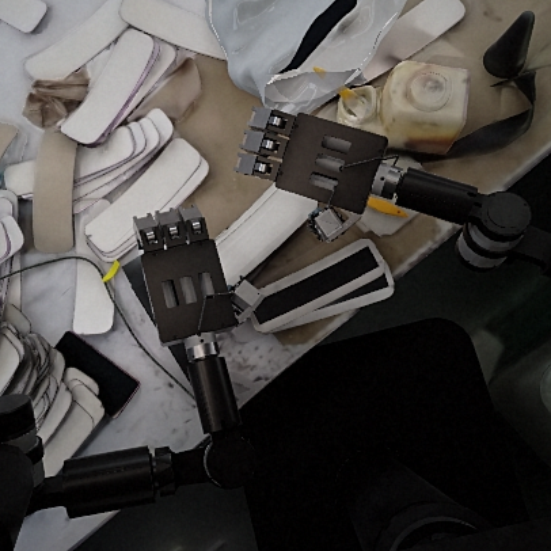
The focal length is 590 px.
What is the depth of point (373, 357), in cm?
130.0
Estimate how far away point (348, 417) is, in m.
1.284
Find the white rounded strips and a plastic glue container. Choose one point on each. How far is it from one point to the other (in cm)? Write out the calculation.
White rounded strips: at (120, 228), depth ≈ 104.8 cm
Plastic glue container: at (401, 130), depth ≈ 96.4 cm
Gap across the image ≈ 50.2 cm
Depth gap = 104.8 - 96.4 = 8.4 cm
Distance = sqrt(gap across the image^2 + depth gap^2) = sqrt(50.2^2 + 8.4^2) = 50.9 cm
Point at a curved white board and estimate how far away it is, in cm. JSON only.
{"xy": [98, 26], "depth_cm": 113.0}
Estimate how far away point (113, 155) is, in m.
1.070
